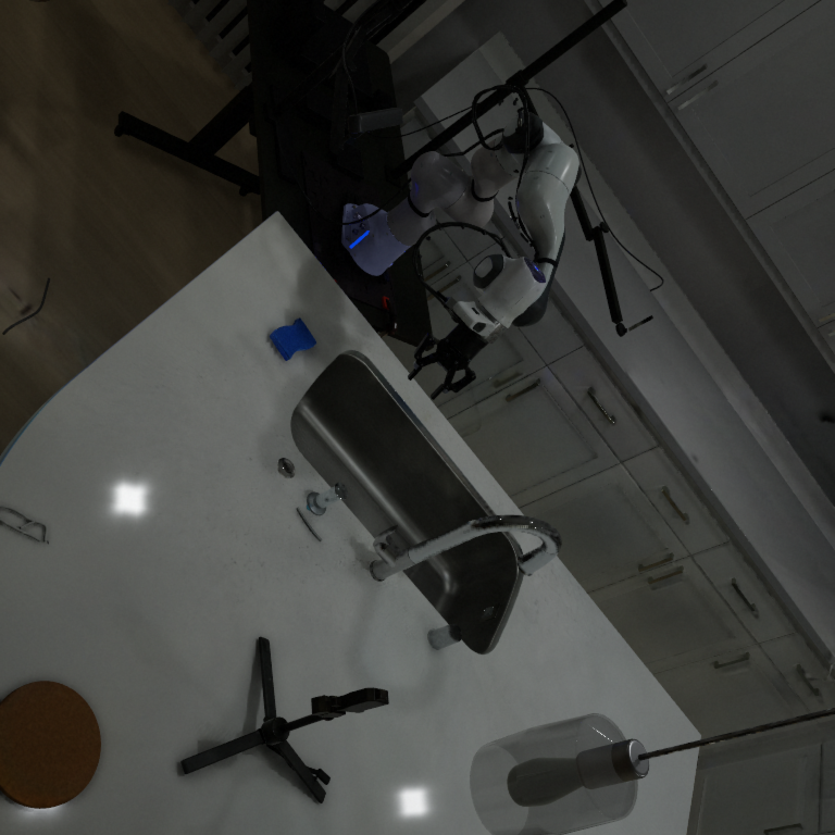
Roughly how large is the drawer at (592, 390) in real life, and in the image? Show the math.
Real span: about 47.3 cm
Endpoints: (566, 354), (639, 453)
Span in the image = sqrt((639 - 566)^2 + (453 - 354)^2) = 123 px
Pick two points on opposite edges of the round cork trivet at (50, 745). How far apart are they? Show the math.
Real span: about 18.1 cm
Endpoints: (50, 681), (50, 807)
Span in the image = 807 - 681 = 126 px
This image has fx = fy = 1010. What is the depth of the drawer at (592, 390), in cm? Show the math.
Depth = focal length * real span / span in the image = 1010 * 47.3 / 123 = 388.4 cm
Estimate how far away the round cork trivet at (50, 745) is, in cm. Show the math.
Depth = focal length * real span / span in the image = 1010 * 18.1 / 126 = 145.1 cm
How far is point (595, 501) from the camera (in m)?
3.920
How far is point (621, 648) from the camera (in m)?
2.788
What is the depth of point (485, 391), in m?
3.810
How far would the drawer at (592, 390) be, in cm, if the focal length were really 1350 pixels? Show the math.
Depth = focal length * real span / span in the image = 1350 * 47.3 / 123 = 519.1 cm
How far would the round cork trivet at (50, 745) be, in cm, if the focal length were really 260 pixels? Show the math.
Depth = focal length * real span / span in the image = 260 * 18.1 / 126 = 37.3 cm
